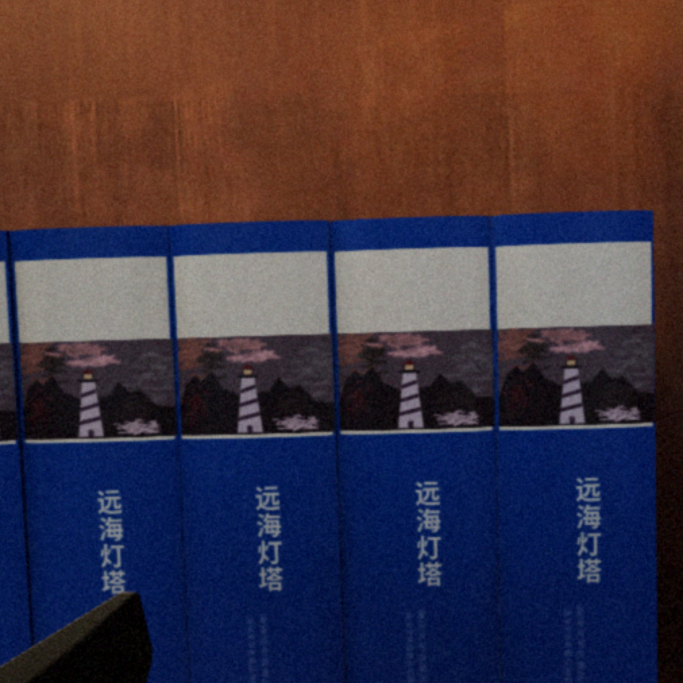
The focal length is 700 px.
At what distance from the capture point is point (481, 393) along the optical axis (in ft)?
0.700

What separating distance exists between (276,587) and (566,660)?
0.094 m

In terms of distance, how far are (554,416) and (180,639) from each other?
137 millimetres

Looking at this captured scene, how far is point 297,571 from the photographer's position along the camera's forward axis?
21.7 cm

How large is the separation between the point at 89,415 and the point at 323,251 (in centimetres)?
8.8

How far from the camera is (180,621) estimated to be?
0.223 meters

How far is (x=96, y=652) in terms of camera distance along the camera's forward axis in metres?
0.097

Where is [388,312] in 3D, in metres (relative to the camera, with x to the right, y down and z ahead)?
(0.014, -0.009, 0.215)

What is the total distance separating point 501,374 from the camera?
0.213 metres

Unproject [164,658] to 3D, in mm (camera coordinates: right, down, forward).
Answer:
(-56, 100, 222)

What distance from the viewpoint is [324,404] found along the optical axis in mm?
217

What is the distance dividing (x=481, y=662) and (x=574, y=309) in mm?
114

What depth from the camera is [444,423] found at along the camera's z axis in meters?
0.213

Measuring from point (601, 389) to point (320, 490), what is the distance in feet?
0.301

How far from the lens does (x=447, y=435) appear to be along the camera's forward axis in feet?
0.700

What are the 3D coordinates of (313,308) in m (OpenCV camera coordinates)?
(-0.008, -0.010, 0.217)

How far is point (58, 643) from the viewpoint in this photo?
3.67 inches

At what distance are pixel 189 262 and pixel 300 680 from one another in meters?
0.135
